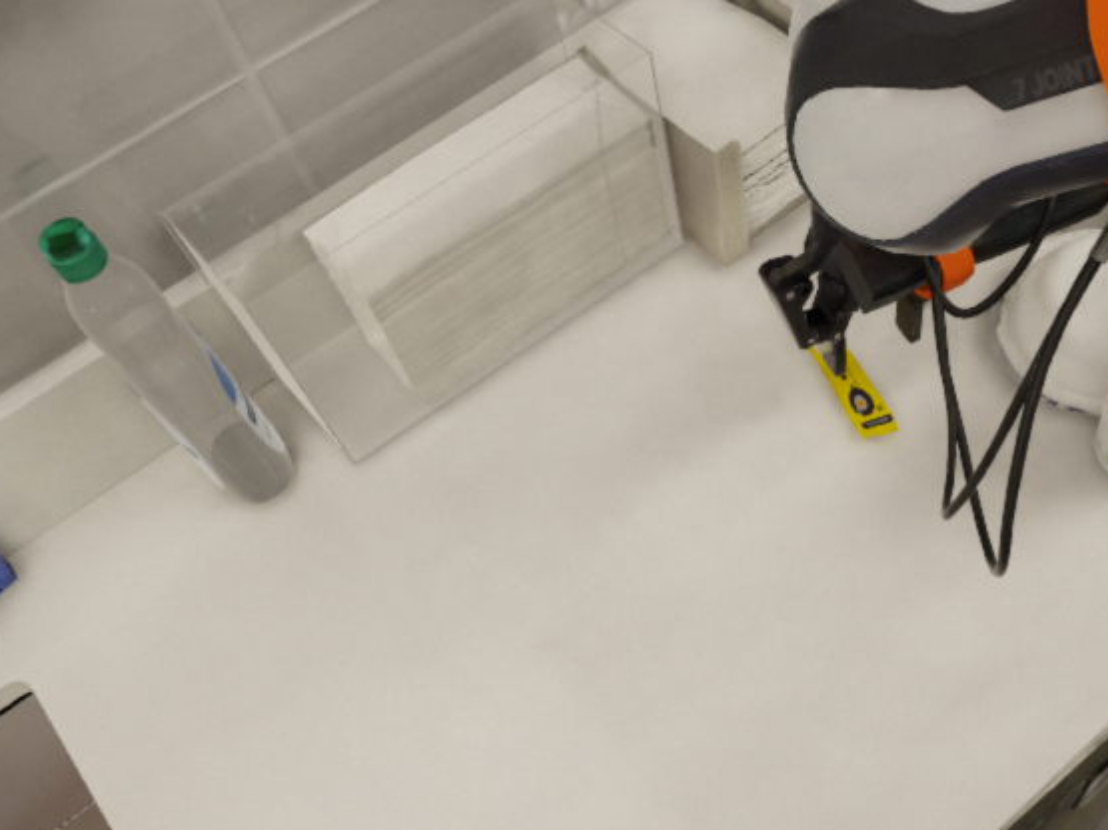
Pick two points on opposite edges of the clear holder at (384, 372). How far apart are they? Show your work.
True size ≈ 31.5 cm
Opposite edges: (249, 343), (654, 69)
Size in the image = √((654 − 249)² + (343 − 69)²) = 489 px
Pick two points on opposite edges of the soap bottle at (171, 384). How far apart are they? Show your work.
True size ≈ 5.1 cm
Opposite edges: (147, 405), (211, 351)
Size in the image = √((211 − 147)² + (405 − 351)²) = 84 px
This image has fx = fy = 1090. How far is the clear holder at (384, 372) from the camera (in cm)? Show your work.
Distance = focal length × true size / size in the image = 1090 × 31.5 / 489 = 70.2 cm
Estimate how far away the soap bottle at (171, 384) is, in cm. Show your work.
Distance = focal length × true size / size in the image = 1090 × 5.1 / 84 = 66.2 cm
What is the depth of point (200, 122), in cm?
67.6
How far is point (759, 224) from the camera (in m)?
0.816
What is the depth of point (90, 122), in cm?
63.4
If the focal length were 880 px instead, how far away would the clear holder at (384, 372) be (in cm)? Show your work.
Distance = focal length × true size / size in the image = 880 × 31.5 / 489 = 56.7 cm
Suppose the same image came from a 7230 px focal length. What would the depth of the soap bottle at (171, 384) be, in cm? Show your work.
Distance = focal length × true size / size in the image = 7230 × 5.1 / 84 = 439.0 cm
